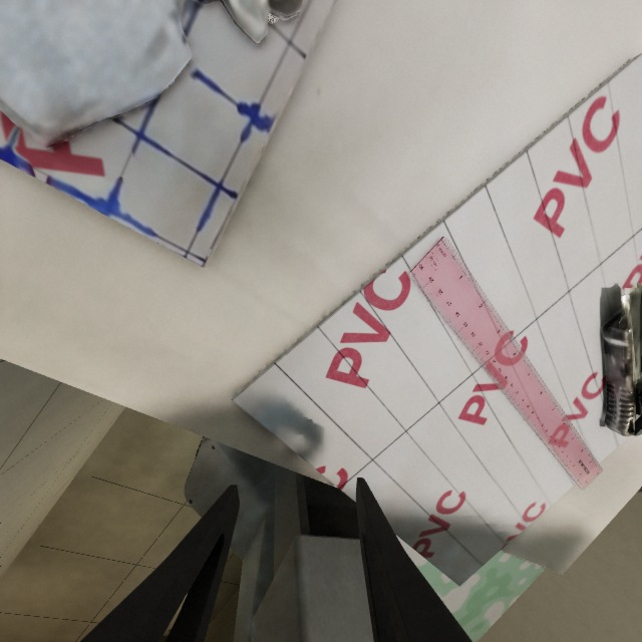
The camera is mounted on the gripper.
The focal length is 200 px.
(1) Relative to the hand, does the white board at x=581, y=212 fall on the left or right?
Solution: right
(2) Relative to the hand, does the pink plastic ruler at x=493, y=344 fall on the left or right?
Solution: right
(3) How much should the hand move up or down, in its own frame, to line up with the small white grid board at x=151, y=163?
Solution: 14.0 cm up
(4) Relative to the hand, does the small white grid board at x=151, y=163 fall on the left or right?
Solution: left
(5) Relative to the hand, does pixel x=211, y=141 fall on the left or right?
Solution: left
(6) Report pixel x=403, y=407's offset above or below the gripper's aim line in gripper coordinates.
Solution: 1.0 cm up
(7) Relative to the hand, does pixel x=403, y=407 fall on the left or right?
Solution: right
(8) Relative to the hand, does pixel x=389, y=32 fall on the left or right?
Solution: right
